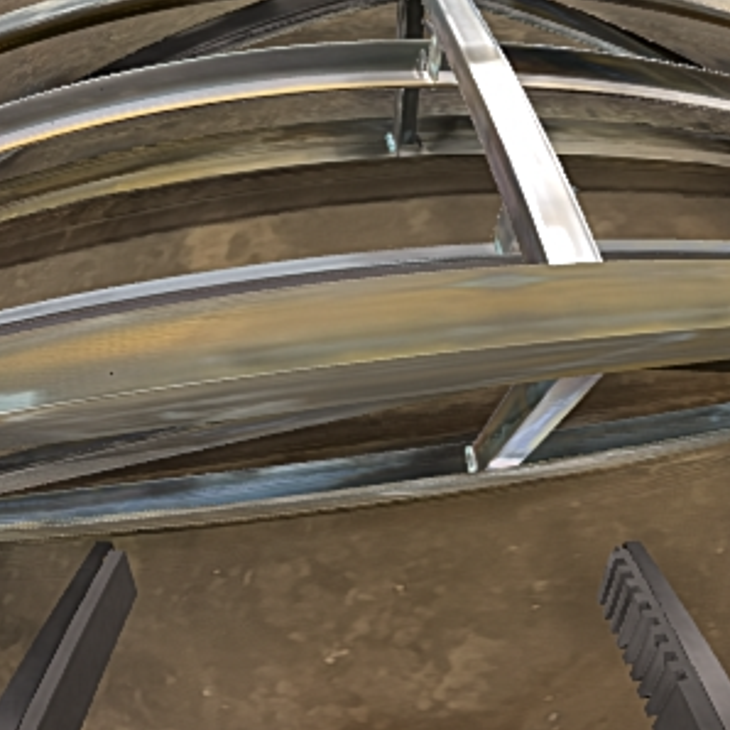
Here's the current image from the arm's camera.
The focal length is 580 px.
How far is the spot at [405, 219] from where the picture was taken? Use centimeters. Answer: 82.0 centimeters
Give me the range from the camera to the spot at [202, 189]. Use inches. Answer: 33.6 inches
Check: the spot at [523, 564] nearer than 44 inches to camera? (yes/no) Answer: yes
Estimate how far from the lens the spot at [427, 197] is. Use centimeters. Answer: 84.3 centimeters
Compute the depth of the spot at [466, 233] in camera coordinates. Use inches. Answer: 31.8 inches
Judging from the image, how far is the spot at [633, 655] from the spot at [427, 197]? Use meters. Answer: 0.819 meters
